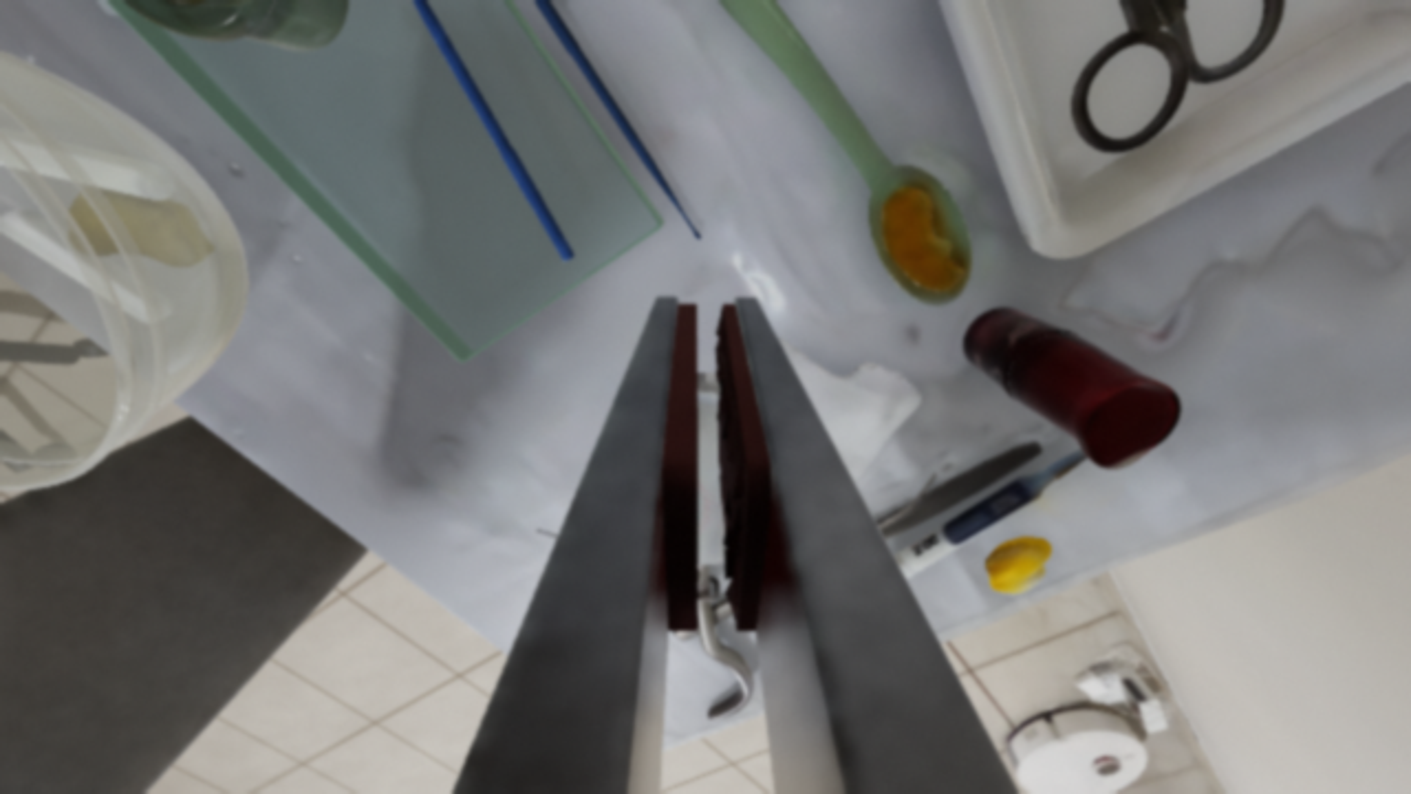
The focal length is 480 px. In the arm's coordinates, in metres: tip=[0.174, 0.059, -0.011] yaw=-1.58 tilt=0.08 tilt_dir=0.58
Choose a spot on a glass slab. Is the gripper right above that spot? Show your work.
Glass slab: pixel (442, 177)
Spot straight below the gripper: (712, 272)
Offset right in the picture: about -0.075 m
Offset up in the picture: about 0.027 m
Picture right, in the arm's axes = (cos(yaw), sin(yaw)) = (cos(-1.58), sin(-1.58)) = (-0.009, -1.000)
Picture up, in the arm's axes = (-sin(yaw), cos(yaw)) = (1.000, -0.009)
Move = offset right * picture right + offset up * picture up = -0.075 * (-0.009, -1.000) + 0.027 * (1.000, -0.009) = (0.028, 0.075) m
Target = tip + move = (0.174, 0.059) + (0.028, 0.075) = (0.202, 0.134) m
Length of the move = sqrt(0.028^2 + 0.075^2) = 0.080 m
Lined up (within 0.02 m)? 0.080 >= 0.02, so no
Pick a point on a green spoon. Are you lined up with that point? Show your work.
Green spoon: pixel (924, 234)
Spot straight below the gripper: (712, 272)
Offset right in the picture: about 0.061 m
Offset up in the picture: about 0.013 m
Picture right, in the arm's axes = (cos(yaw), sin(yaw)) = (cos(-1.58), sin(-1.58)) = (-0.009, -1.000)
Picture up, in the arm's axes = (-sin(yaw), cos(yaw)) = (1.000, -0.009)
Move = offset right * picture right + offset up * picture up = 0.061 * (-0.009, -1.000) + 0.013 * (1.000, -0.009) = (0.012, -0.061) m
Target = tip + move = (0.174, 0.059) + (0.012, -0.061) = (0.186, -0.002) m
Length of the move = sqrt(0.012^2 + (-0.061)^2) = 0.062 m
Lined up (within 0.02 m)? 0.062 >= 0.02, so no
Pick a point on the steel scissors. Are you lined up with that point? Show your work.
Steel scissors: pixel (1149, 16)
Spot straight below the gripper: (712, 272)
Offset right in the picture: about 0.105 m
Offset up in the picture: about 0.064 m
Picture right, in the arm's axes = (cos(yaw), sin(yaw)) = (cos(-1.58), sin(-1.58)) = (-0.009, -1.000)
Picture up, in the arm's axes = (-sin(yaw), cos(yaw)) = (1.000, -0.009)
Move = offset right * picture right + offset up * picture up = 0.105 * (-0.009, -1.000) + 0.064 * (1.000, -0.009) = (0.063, -0.106) m
Target = tip + move = (0.174, 0.059) + (0.063, -0.106) = (0.237, -0.047) m
Length of the move = sqrt(0.063^2 + (-0.106)^2) = 0.123 m
Lined up (within 0.02 m)? 0.123 >= 0.02, so no
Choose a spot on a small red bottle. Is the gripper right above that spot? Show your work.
Small red bottle: pixel (1008, 338)
Spot straight below the gripper: (712, 272)
Offset right in the picture: about 0.084 m
Offset up in the picture: about -0.013 m
Picture right, in the arm's axes = (cos(yaw), sin(yaw)) = (cos(-1.58), sin(-1.58)) = (-0.009, -1.000)
Picture up, in the arm's axes = (-sin(yaw), cos(yaw)) = (1.000, -0.009)
Move = offset right * picture right + offset up * picture up = 0.084 * (-0.009, -1.000) + (-0.013) * (1.000, -0.009) = (-0.014, -0.084) m
Target = tip + move = (0.174, 0.059) + (-0.014, -0.084) = (0.160, -0.025) m
Length of the move = sqrt((-0.014)^2 + (-0.084)^2) = 0.085 m
Lined up (within 0.02 m)? 0.085 >= 0.02, so no
